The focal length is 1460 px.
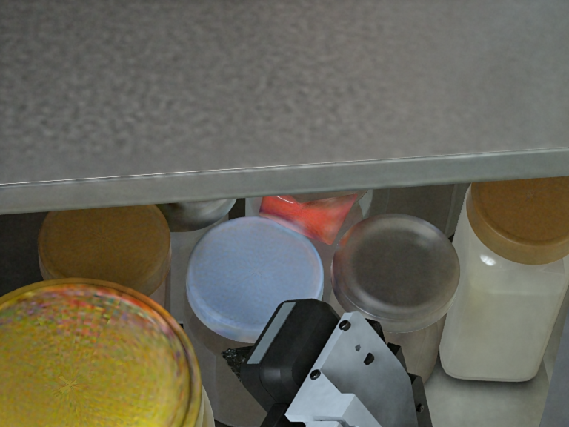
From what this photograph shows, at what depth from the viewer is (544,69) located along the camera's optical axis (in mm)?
581

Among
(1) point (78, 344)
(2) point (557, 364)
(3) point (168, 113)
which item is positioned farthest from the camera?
(1) point (78, 344)

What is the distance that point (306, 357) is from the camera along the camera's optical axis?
0.536 metres

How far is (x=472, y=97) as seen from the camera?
571mm

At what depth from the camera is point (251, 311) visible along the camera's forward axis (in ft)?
2.404

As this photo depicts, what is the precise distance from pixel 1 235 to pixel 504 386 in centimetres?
31.3

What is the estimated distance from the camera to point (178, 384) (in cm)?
64.7

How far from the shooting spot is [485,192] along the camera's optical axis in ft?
2.443

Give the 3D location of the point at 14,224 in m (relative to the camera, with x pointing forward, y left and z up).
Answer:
(0.891, 0.165, -0.007)

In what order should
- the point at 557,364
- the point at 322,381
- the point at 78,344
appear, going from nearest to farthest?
the point at 557,364, the point at 322,381, the point at 78,344

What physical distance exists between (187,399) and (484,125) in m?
0.183

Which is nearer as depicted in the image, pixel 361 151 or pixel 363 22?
pixel 361 151

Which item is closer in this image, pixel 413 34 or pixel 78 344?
pixel 413 34

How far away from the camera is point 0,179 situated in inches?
21.11

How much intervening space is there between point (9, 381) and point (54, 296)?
1.86 inches

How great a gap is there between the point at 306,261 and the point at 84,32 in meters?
0.217

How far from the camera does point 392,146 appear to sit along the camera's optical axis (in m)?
0.554

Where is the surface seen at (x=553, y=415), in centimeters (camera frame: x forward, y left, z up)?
(25.4, -4.7, -3.5)

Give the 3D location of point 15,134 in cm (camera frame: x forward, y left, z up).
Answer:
(54.9, 10.1, 3.0)

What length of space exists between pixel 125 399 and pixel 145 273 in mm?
86

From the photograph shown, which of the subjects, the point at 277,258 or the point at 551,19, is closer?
the point at 551,19

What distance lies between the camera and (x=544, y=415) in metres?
0.275

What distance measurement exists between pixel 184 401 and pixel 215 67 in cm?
15.5
